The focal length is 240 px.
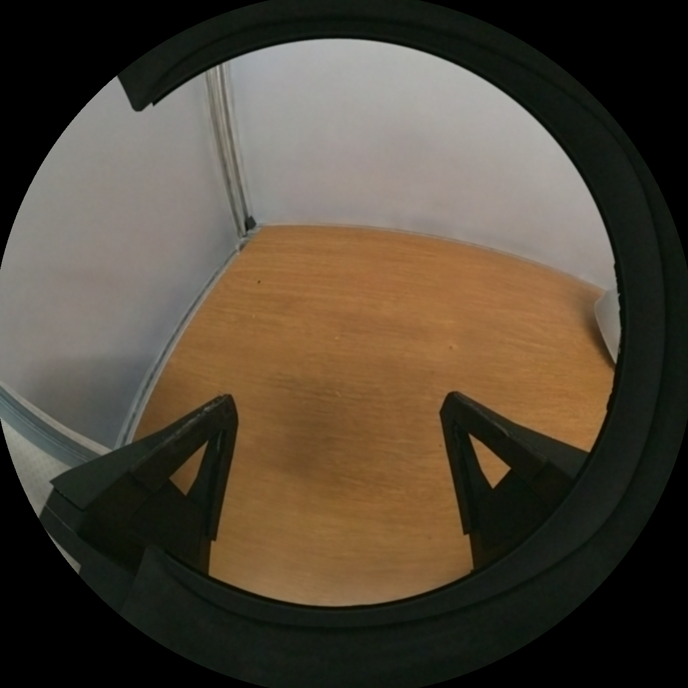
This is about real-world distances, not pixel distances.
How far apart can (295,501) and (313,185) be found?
1.509ft

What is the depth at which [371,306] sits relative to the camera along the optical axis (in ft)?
0.90

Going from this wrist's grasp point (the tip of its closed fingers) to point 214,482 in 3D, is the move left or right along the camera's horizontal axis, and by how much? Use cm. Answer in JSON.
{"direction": "left", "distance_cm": 4.7}

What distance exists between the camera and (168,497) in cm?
4.7

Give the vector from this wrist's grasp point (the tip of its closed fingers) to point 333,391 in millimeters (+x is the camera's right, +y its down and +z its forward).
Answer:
(-7, 14, 113)

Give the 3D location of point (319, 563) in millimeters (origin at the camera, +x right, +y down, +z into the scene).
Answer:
(-18, 159, 124)

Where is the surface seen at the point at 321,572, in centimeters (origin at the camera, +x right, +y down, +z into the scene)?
(-1.6, 16.5, 12.0)

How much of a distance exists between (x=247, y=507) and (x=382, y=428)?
0.420 ft

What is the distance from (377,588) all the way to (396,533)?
49 mm

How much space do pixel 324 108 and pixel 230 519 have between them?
1.711 ft

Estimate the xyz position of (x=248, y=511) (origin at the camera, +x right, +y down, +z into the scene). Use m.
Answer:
(-0.074, 0.129, 0.146)

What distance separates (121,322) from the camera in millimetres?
212

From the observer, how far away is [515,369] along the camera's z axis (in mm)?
220

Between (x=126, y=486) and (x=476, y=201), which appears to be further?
(x=476, y=201)

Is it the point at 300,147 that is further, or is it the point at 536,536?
the point at 300,147

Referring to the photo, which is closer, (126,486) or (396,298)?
(126,486)

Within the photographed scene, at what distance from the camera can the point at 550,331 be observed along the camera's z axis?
25.4 centimetres

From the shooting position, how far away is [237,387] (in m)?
0.21

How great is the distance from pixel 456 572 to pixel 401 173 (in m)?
0.51

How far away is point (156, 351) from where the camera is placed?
0.28 metres

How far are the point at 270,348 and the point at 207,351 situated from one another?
74 mm

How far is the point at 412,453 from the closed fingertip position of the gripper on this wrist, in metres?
0.12

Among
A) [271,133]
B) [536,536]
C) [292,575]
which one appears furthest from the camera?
[271,133]

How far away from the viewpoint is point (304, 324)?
0.26m

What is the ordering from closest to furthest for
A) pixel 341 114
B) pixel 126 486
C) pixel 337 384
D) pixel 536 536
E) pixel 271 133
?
1. pixel 536 536
2. pixel 126 486
3. pixel 337 384
4. pixel 341 114
5. pixel 271 133

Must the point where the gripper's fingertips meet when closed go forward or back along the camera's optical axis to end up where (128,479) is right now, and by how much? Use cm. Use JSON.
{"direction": "back", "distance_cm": 6.4}

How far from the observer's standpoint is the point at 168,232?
10.29 inches
